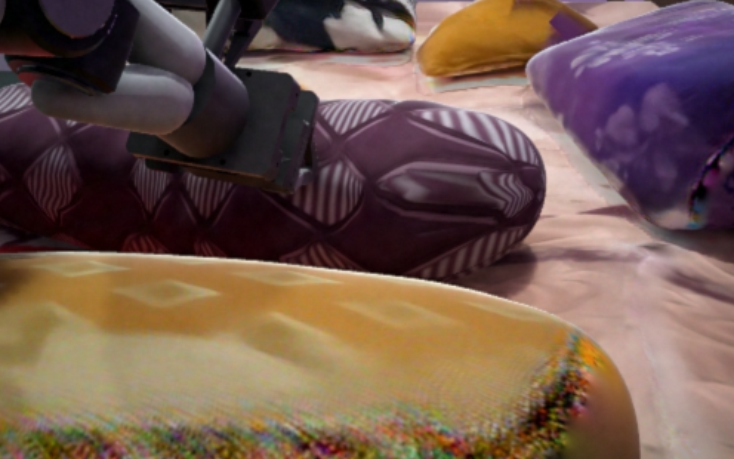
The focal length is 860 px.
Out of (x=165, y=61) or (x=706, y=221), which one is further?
(x=706, y=221)

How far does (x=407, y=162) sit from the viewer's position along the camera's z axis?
1.938 ft

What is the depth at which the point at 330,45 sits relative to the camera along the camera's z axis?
1160 millimetres

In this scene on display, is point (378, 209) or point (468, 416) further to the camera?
point (378, 209)

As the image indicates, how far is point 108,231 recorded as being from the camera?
679 mm

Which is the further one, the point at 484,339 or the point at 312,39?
the point at 312,39

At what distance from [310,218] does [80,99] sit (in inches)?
8.46

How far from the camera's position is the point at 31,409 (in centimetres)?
32.4

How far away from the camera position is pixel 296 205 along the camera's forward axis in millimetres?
612

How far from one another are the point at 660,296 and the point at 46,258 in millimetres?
409

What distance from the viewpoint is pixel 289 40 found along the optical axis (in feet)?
3.824

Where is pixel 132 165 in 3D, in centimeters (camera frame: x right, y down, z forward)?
(-18.2, -5.0, 66.1)

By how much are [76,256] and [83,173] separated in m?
0.279

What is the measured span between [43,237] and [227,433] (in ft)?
1.566

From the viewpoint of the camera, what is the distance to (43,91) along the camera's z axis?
42.4 centimetres

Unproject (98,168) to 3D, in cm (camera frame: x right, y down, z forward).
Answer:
(-21.1, -4.8, 66.9)

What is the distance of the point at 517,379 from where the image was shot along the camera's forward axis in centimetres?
33.8
